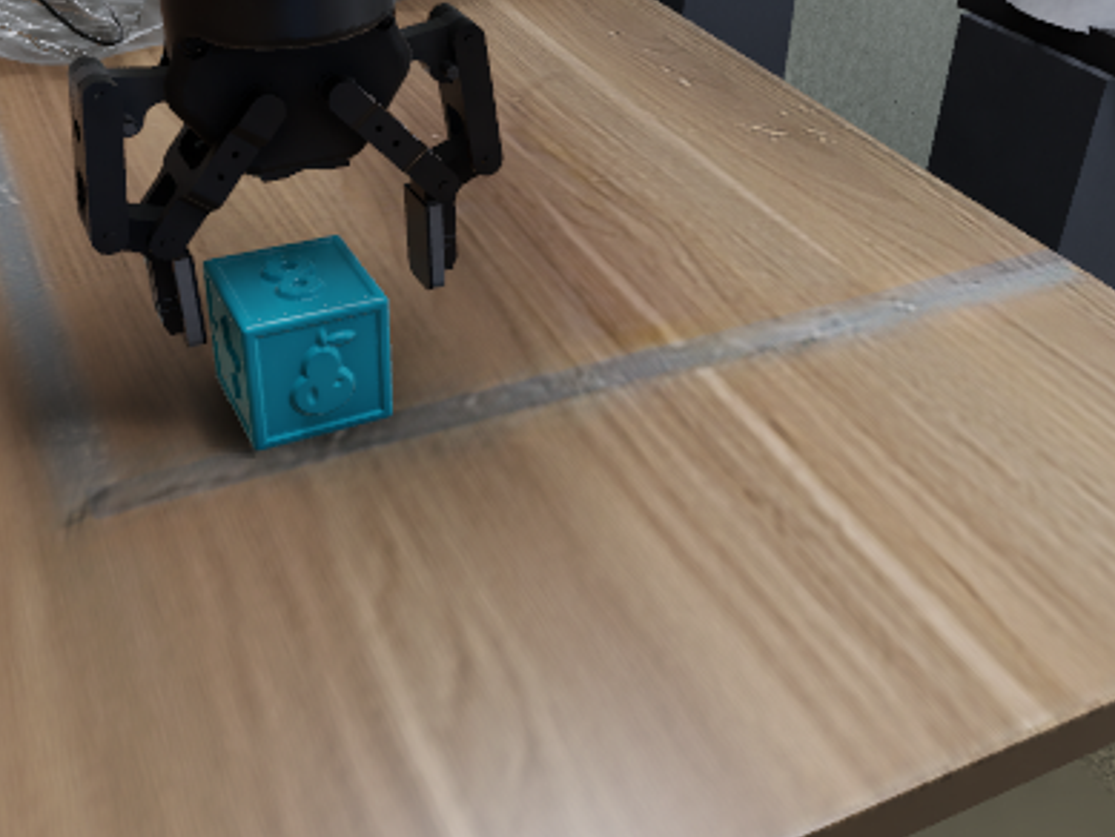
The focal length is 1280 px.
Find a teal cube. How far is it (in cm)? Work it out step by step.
Pixel: (328, 374)
Edges: (283, 244), (322, 435)
Size in pixels = sqrt((322 - 283)^2 + (435 - 244)^2) = 195 px
Actual size: about 7.5 cm
Depth = focal length * actual size / size in pixels = 1280 * 7.5 / 195 = 49.2 cm
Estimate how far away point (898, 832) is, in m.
0.37
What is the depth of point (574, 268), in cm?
60.0
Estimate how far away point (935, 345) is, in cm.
56.0
